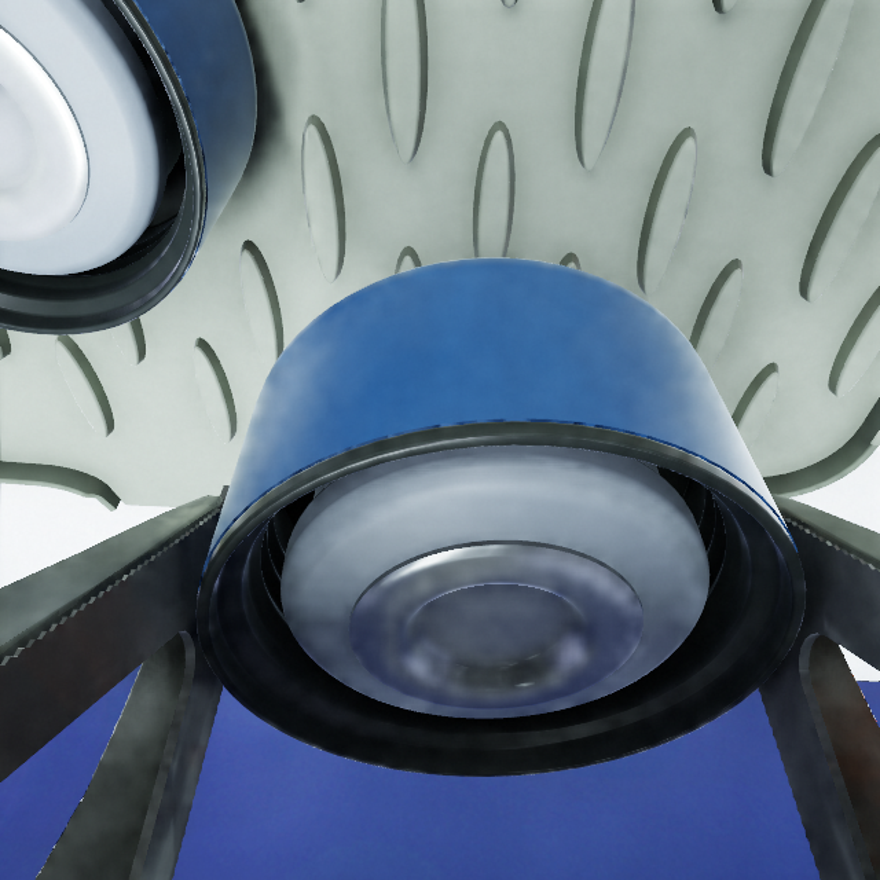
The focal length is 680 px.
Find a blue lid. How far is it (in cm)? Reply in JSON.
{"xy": [473, 457], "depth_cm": 6.3}
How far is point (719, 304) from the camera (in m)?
0.14
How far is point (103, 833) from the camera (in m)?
0.07
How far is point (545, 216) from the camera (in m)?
0.13
